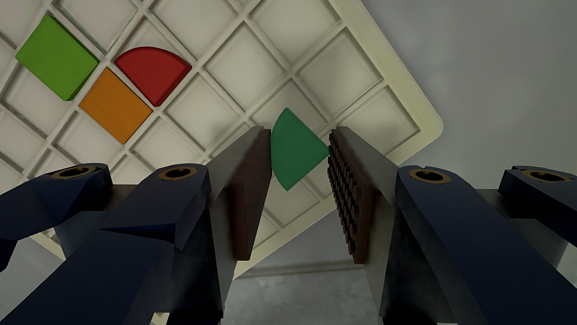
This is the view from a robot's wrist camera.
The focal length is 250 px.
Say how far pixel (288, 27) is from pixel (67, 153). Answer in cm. 13.2cm
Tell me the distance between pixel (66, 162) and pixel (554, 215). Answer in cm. 18.2cm
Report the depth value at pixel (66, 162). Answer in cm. 13.1cm
